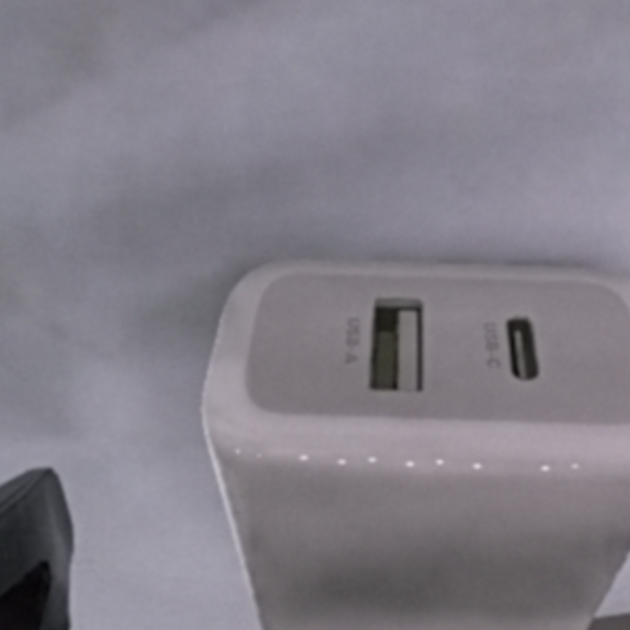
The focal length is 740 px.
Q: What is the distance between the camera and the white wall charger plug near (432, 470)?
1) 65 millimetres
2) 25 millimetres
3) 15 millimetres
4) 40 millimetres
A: 1
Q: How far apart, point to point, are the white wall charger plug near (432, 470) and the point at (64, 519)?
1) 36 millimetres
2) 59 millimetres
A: 2
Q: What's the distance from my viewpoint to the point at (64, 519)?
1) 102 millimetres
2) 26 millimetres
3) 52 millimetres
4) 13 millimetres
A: 1
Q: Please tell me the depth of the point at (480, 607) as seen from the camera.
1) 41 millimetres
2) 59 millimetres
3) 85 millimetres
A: 3
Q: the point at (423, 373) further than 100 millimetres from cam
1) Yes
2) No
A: 2
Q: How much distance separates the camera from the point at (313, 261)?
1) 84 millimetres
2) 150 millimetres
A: 1
